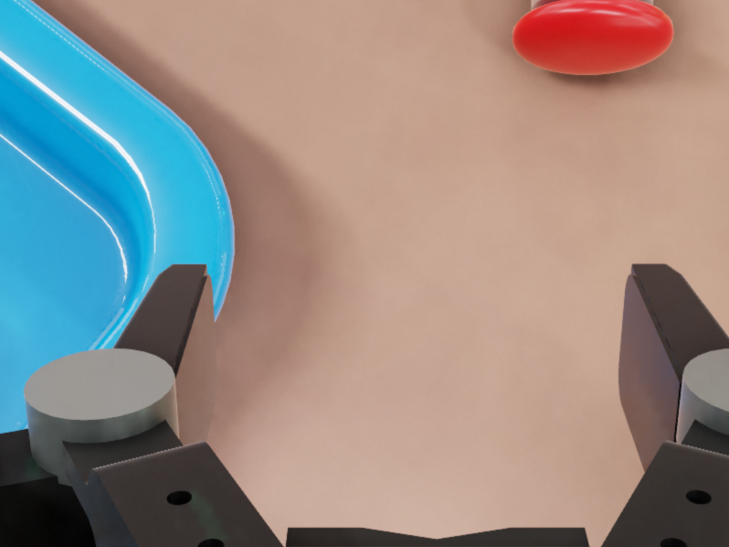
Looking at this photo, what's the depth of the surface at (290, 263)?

I'd estimate 325 mm.

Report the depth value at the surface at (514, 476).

Approximately 317 mm.

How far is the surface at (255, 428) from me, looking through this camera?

I'd say 320 mm.

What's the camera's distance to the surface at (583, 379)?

It's 320 mm away.

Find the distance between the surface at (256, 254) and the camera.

It's about 326 mm away.

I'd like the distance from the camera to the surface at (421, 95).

That's 331 mm.

